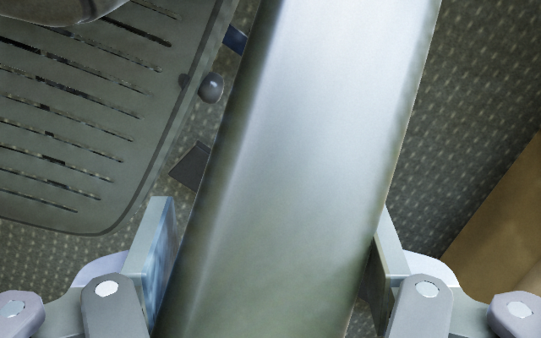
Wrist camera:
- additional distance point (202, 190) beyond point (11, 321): 1.0 in
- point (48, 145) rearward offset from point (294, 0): 13.7 in
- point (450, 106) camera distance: 36.8 in
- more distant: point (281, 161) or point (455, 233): point (455, 233)
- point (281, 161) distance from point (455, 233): 42.1 in
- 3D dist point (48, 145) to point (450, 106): 29.6 in
